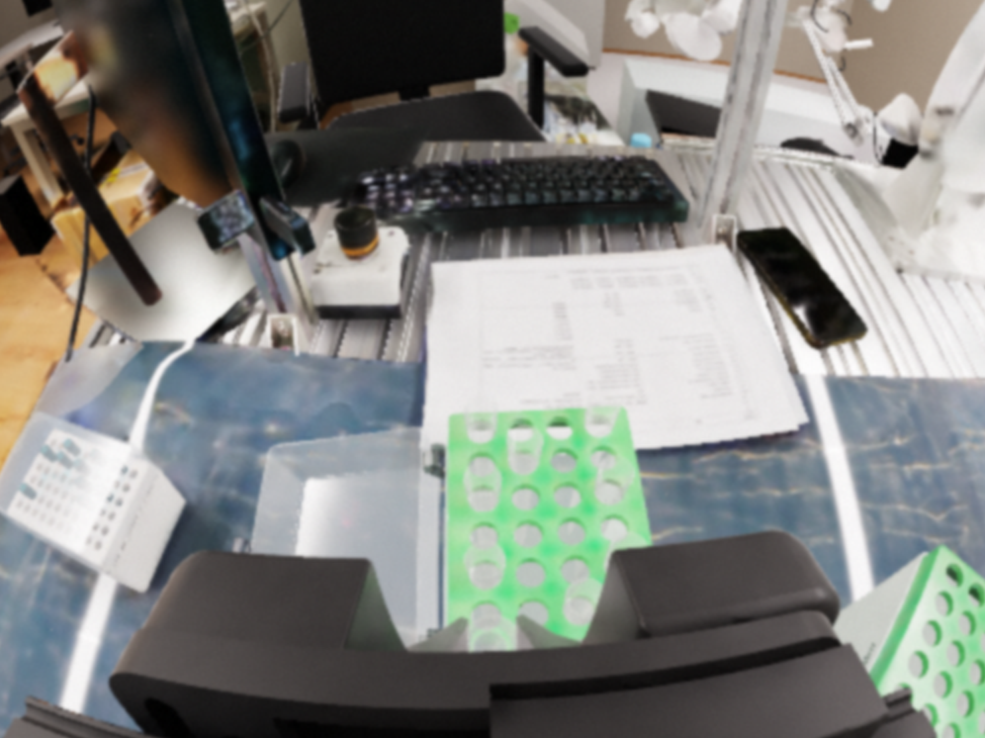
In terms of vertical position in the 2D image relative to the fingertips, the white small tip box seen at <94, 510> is further up.
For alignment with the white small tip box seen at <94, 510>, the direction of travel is left.
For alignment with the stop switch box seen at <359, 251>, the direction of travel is left.
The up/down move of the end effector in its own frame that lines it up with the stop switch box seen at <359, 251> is 1.4 inches up.
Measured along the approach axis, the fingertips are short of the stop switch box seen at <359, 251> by 13.4 inches.
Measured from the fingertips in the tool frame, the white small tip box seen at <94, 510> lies 9.4 inches left, 2.7 inches down and 4.6 inches forward.
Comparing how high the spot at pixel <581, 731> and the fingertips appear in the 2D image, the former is lower.
